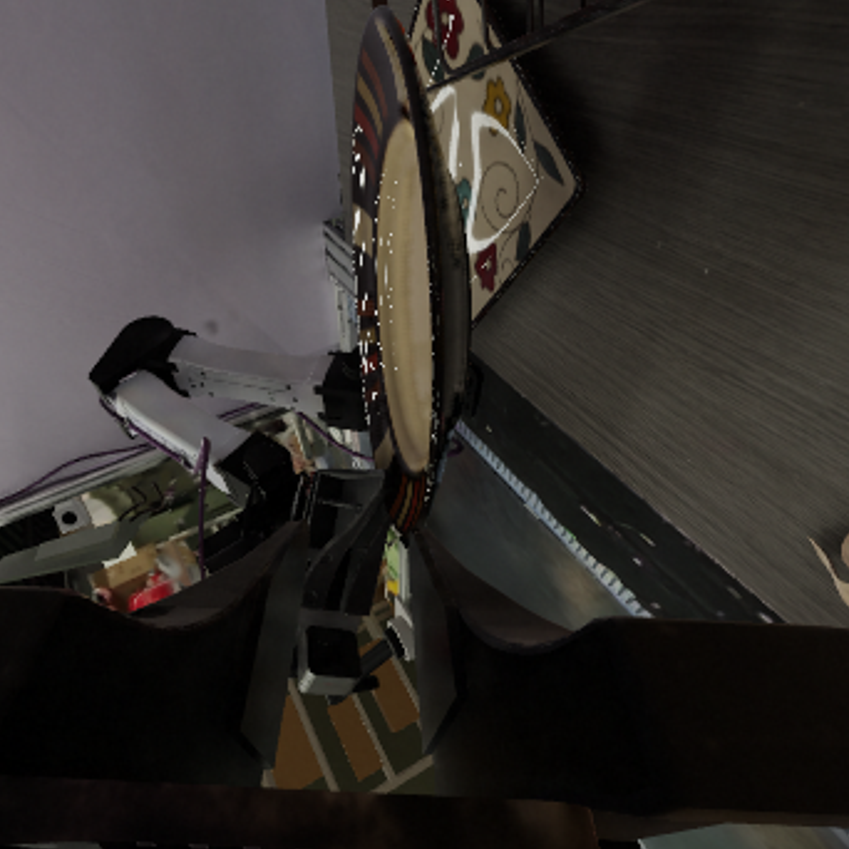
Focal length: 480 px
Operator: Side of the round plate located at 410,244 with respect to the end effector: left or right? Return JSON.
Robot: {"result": "right"}
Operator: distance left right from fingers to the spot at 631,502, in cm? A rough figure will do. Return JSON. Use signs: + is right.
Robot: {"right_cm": 22}
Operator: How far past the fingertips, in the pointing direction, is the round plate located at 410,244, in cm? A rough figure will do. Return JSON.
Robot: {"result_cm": 16}
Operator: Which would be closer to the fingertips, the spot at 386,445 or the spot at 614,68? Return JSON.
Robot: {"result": "spot at 386,445"}
